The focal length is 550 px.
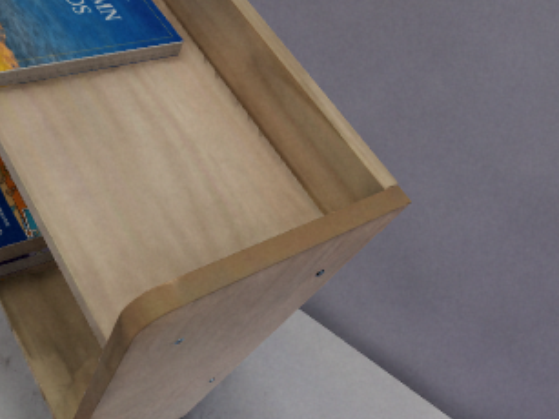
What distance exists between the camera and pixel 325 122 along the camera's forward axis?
14.60 inches

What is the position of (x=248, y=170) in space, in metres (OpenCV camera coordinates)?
(-0.024, -0.027, 0.393)

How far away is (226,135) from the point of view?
0.404m

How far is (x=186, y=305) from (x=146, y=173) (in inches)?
5.21

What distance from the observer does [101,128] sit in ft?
1.171

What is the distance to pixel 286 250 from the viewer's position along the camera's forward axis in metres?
0.289

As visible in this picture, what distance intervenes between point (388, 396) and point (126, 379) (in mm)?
639

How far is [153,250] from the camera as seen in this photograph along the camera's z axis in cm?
32.0

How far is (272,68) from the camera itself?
0.392 meters

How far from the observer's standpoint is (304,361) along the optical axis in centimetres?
83.0

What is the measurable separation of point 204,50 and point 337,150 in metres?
0.147

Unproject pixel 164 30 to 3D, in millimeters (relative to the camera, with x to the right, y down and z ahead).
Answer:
(-89, -136, 422)

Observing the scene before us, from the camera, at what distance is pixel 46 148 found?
32.8 cm

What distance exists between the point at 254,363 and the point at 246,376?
0.024 meters

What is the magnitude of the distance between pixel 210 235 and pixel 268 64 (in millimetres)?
130

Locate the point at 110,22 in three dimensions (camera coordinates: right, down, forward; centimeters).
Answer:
(-12.6, -13.7, 40.1)

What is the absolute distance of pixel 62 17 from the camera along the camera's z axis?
384mm
